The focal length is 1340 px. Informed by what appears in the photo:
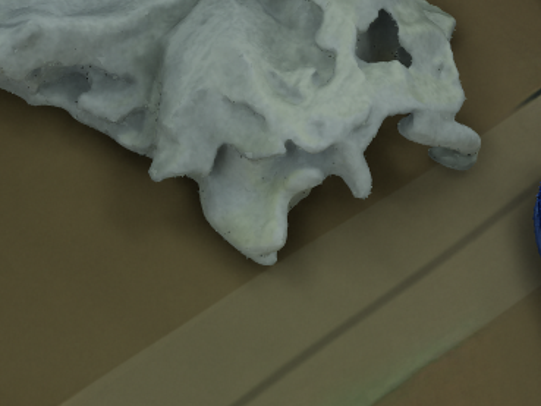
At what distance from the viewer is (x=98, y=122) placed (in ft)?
1.762

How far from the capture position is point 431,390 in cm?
50.3

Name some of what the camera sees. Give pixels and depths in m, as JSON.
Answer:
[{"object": "white cloth", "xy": [176, 18], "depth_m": 0.533}]

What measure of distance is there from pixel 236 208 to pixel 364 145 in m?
0.055

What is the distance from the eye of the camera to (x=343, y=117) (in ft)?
1.624

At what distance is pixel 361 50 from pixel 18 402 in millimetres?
190

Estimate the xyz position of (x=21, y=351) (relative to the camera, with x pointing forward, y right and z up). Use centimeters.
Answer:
(48.9, -9.1, -5.4)

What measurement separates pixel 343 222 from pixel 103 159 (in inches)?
3.92

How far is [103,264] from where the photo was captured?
0.512 m

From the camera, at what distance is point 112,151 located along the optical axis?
0.541 metres

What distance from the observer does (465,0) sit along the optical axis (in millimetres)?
603

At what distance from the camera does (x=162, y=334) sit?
0.499 metres

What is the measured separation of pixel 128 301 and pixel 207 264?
0.113 feet

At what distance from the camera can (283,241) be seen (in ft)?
1.659

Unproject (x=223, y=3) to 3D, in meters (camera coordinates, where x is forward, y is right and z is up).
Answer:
(0.521, -0.018, 0.077)
